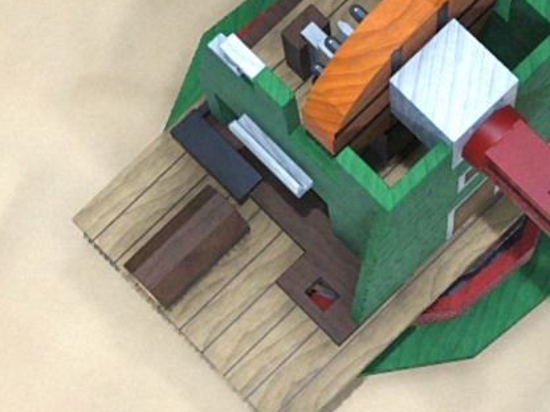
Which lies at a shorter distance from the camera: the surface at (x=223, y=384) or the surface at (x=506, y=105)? The surface at (x=506, y=105).
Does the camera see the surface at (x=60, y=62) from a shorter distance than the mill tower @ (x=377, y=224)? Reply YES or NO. NO.
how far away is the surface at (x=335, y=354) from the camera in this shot 30.5 inches.
